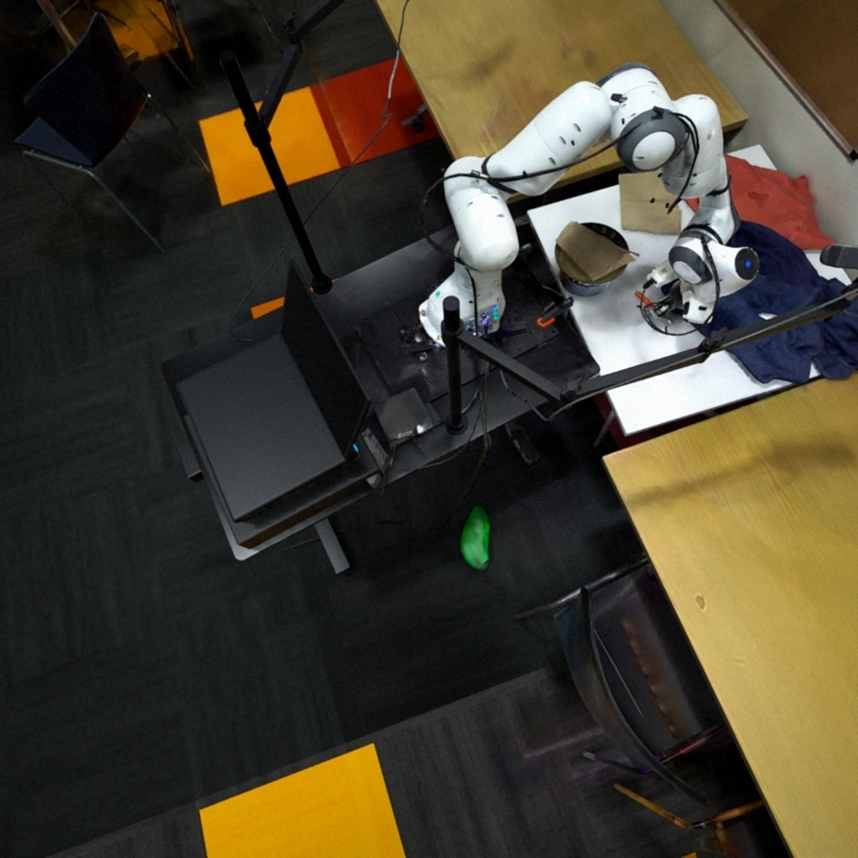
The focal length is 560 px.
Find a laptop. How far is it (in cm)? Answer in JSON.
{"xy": [274, 423], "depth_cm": 124.7}
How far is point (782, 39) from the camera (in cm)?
155.6
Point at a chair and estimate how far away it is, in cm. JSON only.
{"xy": [650, 689], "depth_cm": 148.7}
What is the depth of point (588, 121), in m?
0.94
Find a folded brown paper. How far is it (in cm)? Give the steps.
Location: (578, 239)
Edge pixels: (558, 236), (618, 268)
Apparent size = sqrt((618 - 558)^2 + (268 - 236)^2) = 68 px
Real size: about 18.4 cm
Depth = focal length * real size / apparent size = 560 * 18.4 / 68 = 151.5 cm
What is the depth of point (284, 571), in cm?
209.9
